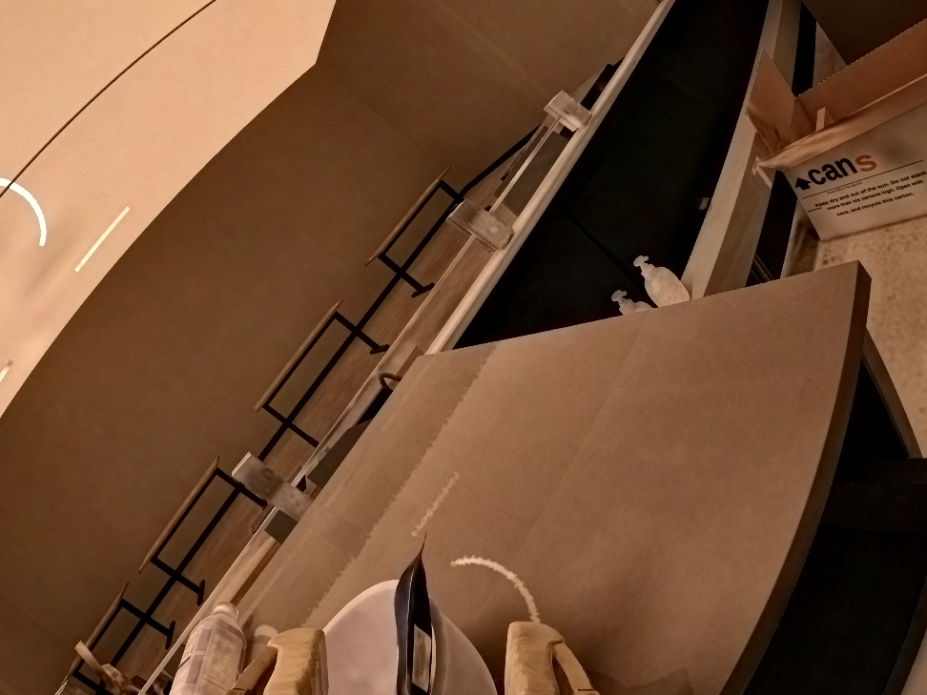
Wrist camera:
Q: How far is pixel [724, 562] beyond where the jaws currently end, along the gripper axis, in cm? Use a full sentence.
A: Projected onto the approach axis, the distance from the fingertips to pixel [724, 562] comes to 3.4cm.
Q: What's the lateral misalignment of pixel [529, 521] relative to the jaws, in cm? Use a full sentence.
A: To be in line with pixel [529, 521], the fingertips should slide 6.7cm to the right.
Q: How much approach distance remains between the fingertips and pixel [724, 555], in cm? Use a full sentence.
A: The along-axis distance from the fingertips to pixel [724, 555] works out to 3.6cm.
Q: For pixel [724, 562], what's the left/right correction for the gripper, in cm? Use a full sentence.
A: The lateral shift required before the jaws line up with pixel [724, 562] is 12.1cm to the right.
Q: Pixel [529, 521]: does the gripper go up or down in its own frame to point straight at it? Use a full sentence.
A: To aim directly at pixel [529, 521], the end effector must shift, in its own frame, down.
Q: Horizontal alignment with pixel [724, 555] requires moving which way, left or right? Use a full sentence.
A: The side of the gripper that pixel [724, 555] is on is the right.
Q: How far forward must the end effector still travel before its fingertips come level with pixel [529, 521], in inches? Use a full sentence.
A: Moving straight along its axis, the tool tip reaches the level of pixel [529, 521] after 6.4in.
